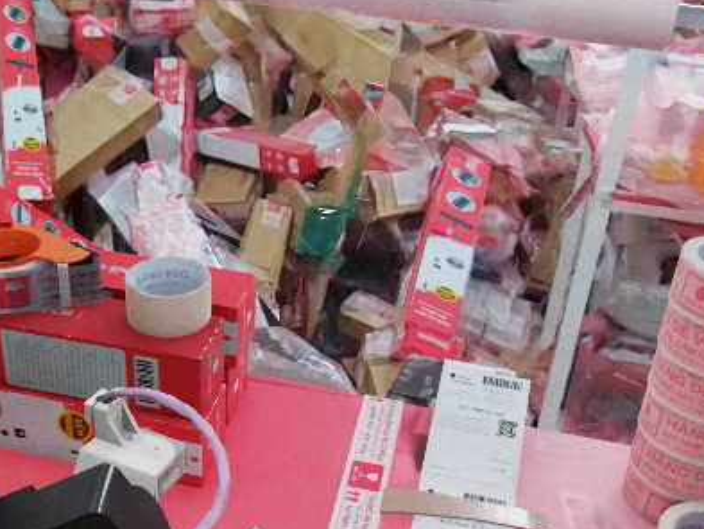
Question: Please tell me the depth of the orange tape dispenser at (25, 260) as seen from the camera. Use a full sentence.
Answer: The depth at the orange tape dispenser at (25, 260) is 84.0 centimetres.

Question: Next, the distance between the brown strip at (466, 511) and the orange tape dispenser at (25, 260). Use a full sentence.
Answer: A straight line from the brown strip at (466, 511) to the orange tape dispenser at (25, 260) would be 51.7 centimetres long.

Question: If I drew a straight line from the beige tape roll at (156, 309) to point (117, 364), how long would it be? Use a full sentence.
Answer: The 3D distance between the beige tape roll at (156, 309) and point (117, 364) comes to 7.0 centimetres.

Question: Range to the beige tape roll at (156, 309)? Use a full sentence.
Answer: The distance from the camera to the beige tape roll at (156, 309) comes out to 81.7 centimetres.

